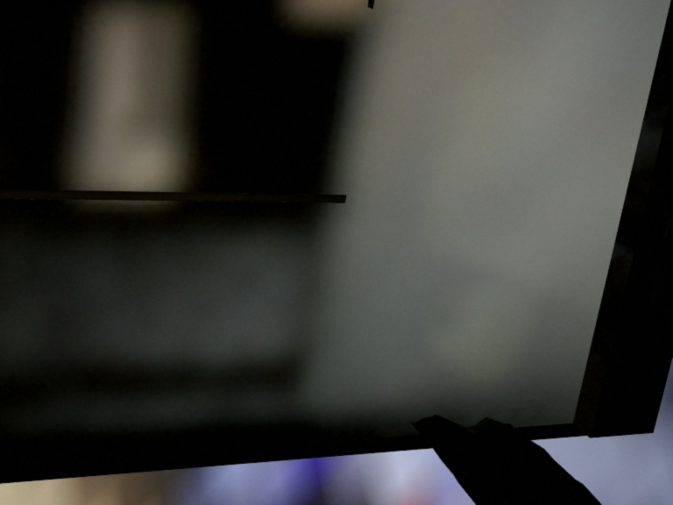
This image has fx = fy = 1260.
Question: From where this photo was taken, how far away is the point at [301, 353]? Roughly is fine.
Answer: About 3.6 m.

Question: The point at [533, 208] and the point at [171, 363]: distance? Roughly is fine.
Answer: Roughly 1.1 m in a straight line.

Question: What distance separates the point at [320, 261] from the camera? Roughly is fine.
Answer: About 3.5 m from the camera.

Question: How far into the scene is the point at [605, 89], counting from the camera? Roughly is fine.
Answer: About 3.7 m from the camera.

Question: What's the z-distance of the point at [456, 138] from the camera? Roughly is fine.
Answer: About 3.5 m.

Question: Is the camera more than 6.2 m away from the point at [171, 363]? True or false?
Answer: false

